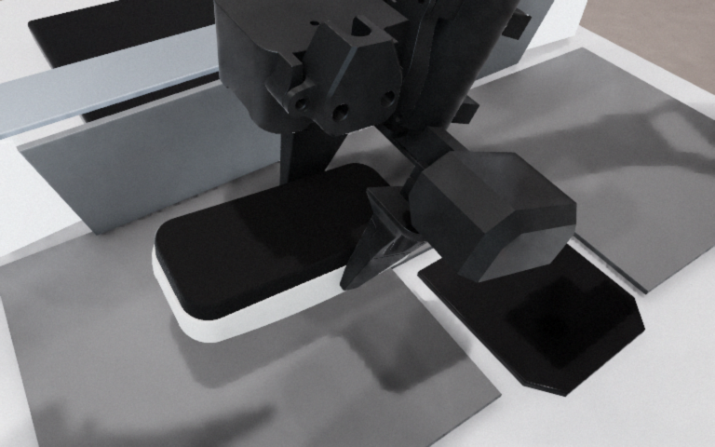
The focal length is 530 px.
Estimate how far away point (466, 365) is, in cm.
31.3
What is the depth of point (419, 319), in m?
0.33
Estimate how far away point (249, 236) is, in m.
0.25
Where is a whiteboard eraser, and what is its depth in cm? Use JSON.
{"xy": [263, 277], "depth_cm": 23.7}
